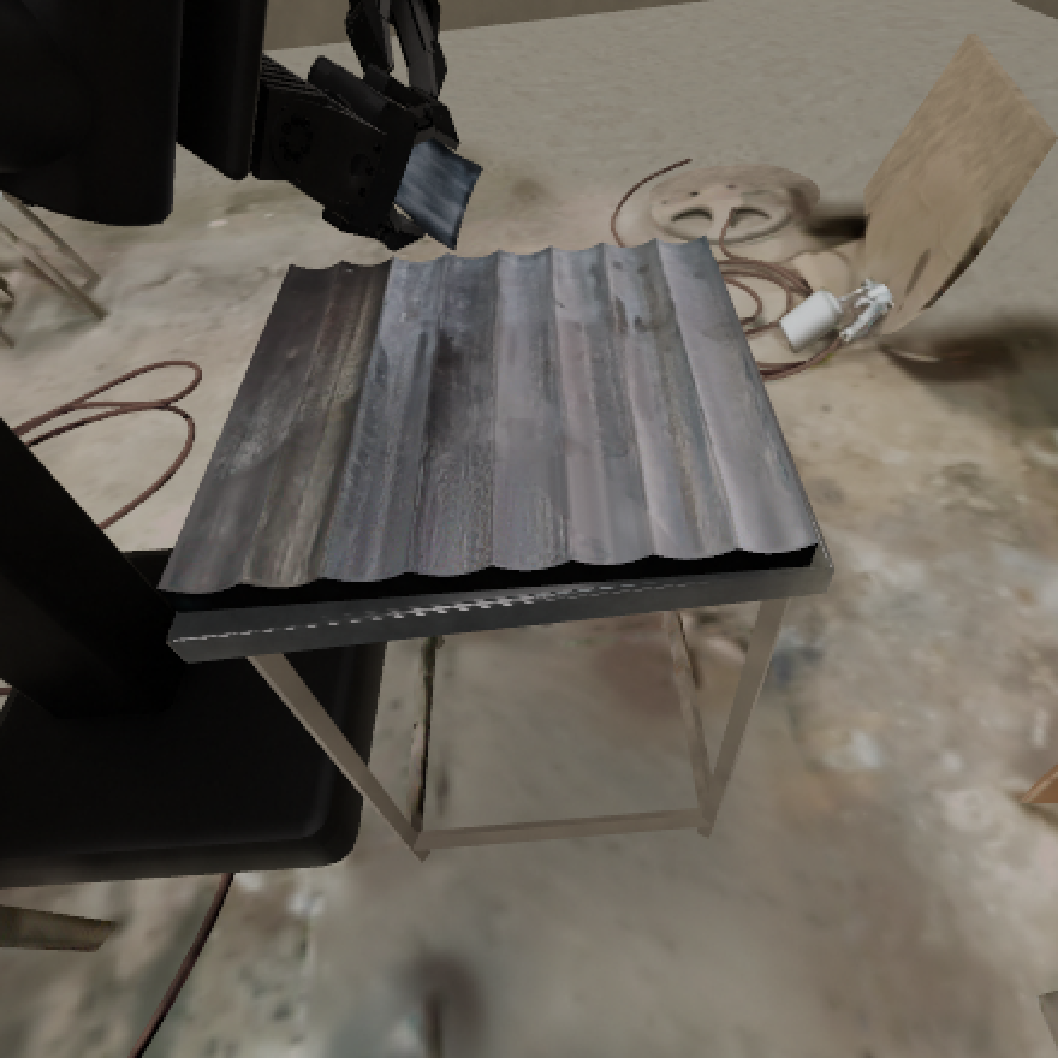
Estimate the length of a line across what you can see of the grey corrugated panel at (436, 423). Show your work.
Physical size ≈ 49.2 cm
Opposite edges: (216, 440), (766, 399)
Size in the image = √((766 - 216)² + (440 - 399)²) = 552 px
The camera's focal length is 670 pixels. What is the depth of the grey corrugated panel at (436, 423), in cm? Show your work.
Distance from the camera = focal length · physical size / size in the image = 670 · 49.2 / 552 = 59.7 cm
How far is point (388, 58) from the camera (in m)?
0.530
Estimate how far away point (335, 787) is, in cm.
94.6
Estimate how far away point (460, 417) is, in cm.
60.6
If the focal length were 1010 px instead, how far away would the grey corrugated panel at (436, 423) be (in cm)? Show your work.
Distance from the camera = focal length · physical size / size in the image = 1010 · 49.2 / 552 = 90.0 cm
